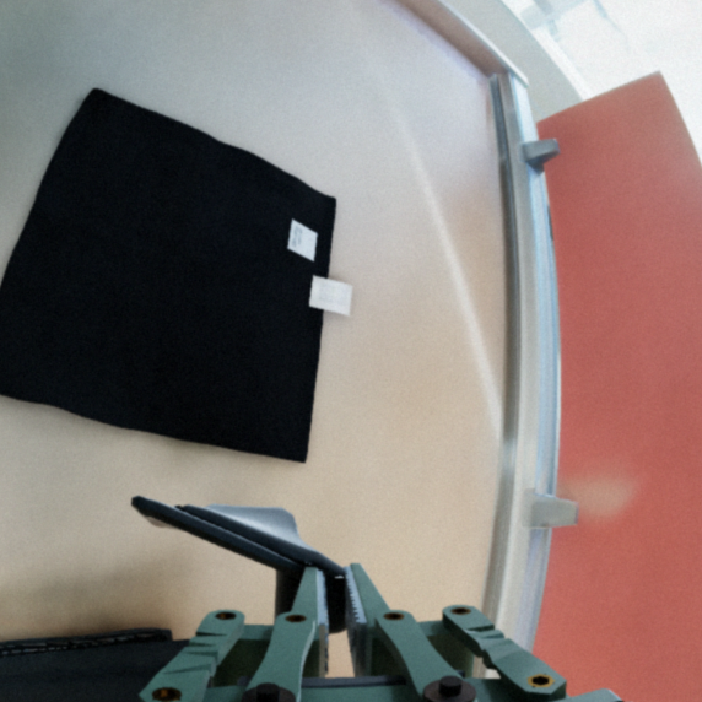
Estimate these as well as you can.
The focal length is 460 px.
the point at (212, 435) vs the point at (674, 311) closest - The point at (212, 435).
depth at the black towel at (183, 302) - 39.1 cm.
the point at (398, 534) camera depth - 51.4 cm.
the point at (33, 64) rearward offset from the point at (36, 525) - 4.3 cm.
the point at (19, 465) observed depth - 27.9 cm.
